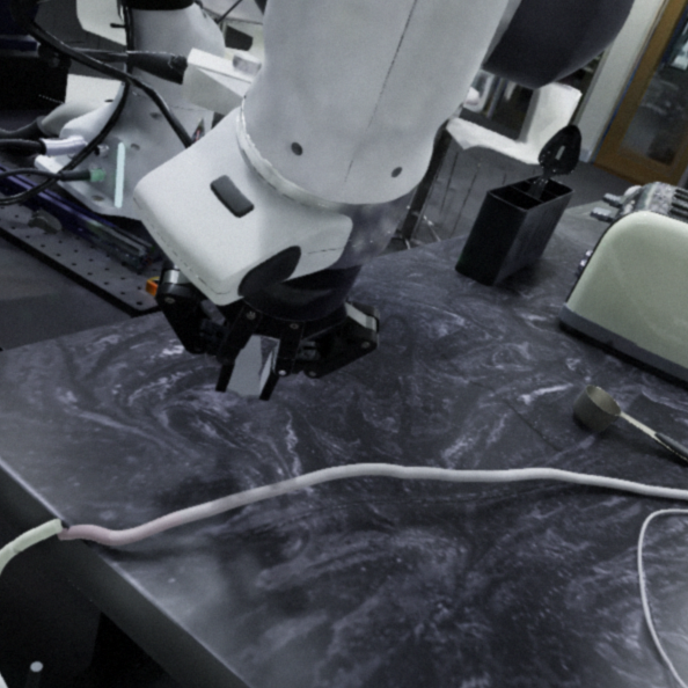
Tell me how far it is between the black utensil holder seen at (503, 241) and the metal measuring cup seen at (599, 401).
A. 29.1 cm
B. 6.2 cm
C. 13.5 cm
D. 2.9 cm
Answer: A
Depth reading at the dark utensil seen at (568, 151)?
A. 205.1 cm
B. 113.3 cm
Answer: B
Which is further into the scene, the point at (29, 118) or the white cable seen at (191, 516)?
A. the white cable seen at (191, 516)
B. the point at (29, 118)
Answer: B
How far off is the point at (344, 488) from whoever took this picture?
A. 34.7 cm
B. 90.4 cm
C. 56.0 cm
Answer: C
Tell me which of the point at (310, 383) and the black utensil holder seen at (503, 241) is more distant from the lens.
A. the point at (310, 383)
B. the black utensil holder seen at (503, 241)
Answer: B
How much distance separates the camera from the point at (372, 505)?
A. 104.4 cm
B. 55.2 cm
Answer: B
From where this photo was taken, how far away is the metal measuring cup seen at (599, 401)?
A. 77.7 cm
B. 207.0 cm
C. 126.8 cm
D. 47.6 cm
Answer: A
